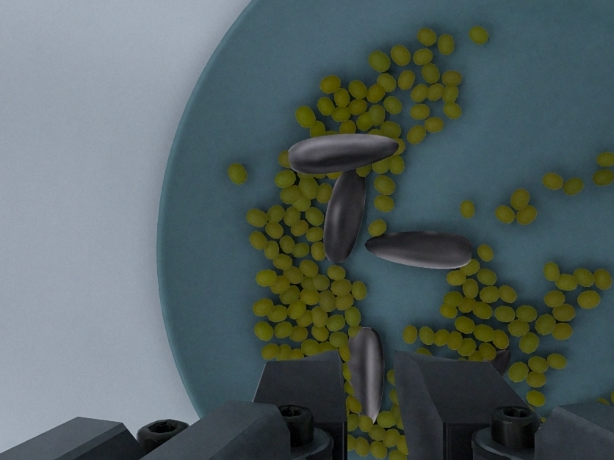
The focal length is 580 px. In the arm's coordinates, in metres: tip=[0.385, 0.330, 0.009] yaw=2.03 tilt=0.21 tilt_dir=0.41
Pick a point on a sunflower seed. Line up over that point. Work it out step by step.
Sunflower seed: at (369, 387)
Where the gripper would land: (360, 317)
Error right in the picture ≈ 0.002 m
Error up in the picture ≈ -0.018 m
Picture right, in the arm's axes = (cos(yaw), sin(yaw)) = (cos(2.03), sin(2.03)) = (-0.443, 0.896)
Picture up, in the arm's axes = (-sin(yaw), cos(yaw)) = (-0.896, -0.443)
Move = error right · picture right + error up · picture up = 0.002 · (-0.443, 0.896) + (-0.018) · (-0.896, -0.443) = (0.015, 0.010) m
Target = tip + move = (0.385, 0.330) + (0.015, 0.010) = (0.400, 0.340) m
Distance to move = √(0.015² + 0.010²) = 0.018 m
Lined up before moving (within 0.02 m)? 0.018 < 0.02, so yes
